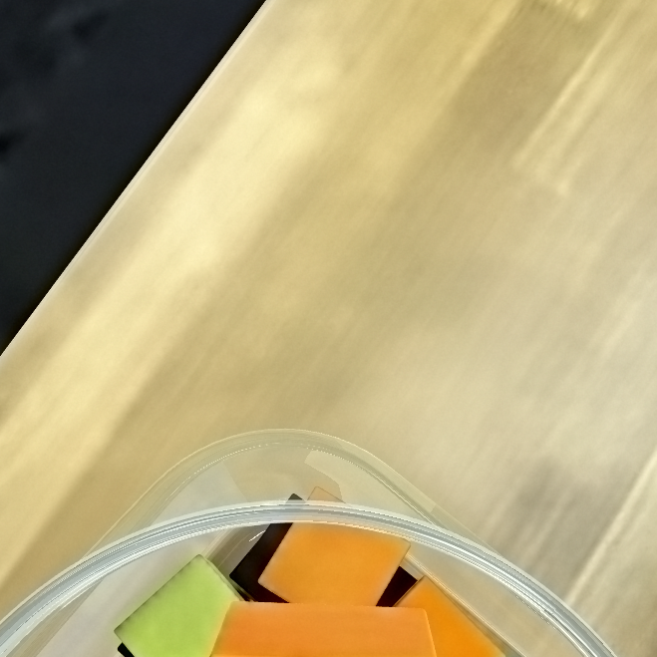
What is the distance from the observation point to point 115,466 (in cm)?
37.8

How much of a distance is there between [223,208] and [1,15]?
90.1 centimetres

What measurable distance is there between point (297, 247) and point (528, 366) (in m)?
0.077

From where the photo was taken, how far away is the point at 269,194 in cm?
39.6

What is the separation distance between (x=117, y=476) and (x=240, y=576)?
0.244ft

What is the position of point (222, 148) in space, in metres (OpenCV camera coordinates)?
(-0.032, -0.055, 0.400)

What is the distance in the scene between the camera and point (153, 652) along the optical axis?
288mm

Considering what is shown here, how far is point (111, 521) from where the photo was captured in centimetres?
37.4

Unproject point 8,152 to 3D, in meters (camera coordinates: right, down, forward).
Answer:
(-0.288, -0.159, 1.185)

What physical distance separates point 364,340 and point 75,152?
85.0cm

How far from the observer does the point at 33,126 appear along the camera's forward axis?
1.191 metres

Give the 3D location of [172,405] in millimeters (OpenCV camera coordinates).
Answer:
(-45, 22, 382)

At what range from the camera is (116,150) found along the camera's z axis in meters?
1.185

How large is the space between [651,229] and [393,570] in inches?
6.11

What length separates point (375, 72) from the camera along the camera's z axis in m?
0.405

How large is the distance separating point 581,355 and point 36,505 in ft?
0.538

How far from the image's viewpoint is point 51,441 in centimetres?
38.0

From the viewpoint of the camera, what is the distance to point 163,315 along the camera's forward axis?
38.8cm
